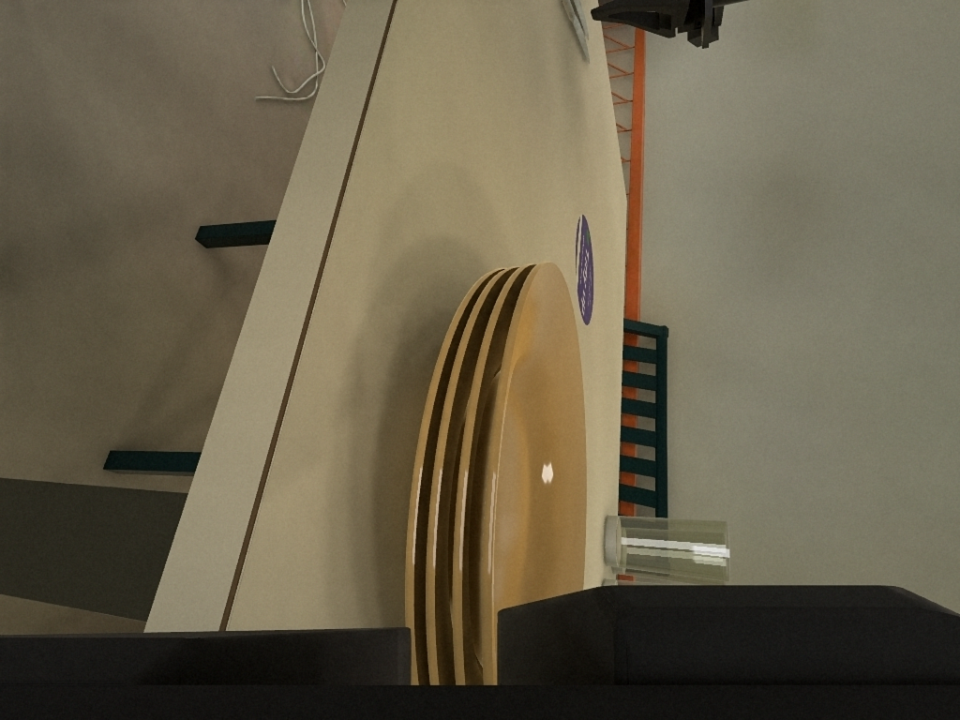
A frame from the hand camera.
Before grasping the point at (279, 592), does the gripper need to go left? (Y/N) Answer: Y
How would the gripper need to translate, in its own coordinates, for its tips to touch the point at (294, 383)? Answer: left: 4.7 centimeters, up: 4.9 centimeters, forward: 5.7 centimeters
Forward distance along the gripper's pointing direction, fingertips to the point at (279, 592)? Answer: around 5.3 centimeters
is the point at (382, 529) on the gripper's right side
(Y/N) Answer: N
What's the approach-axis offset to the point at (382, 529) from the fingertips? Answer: around 10.4 centimeters
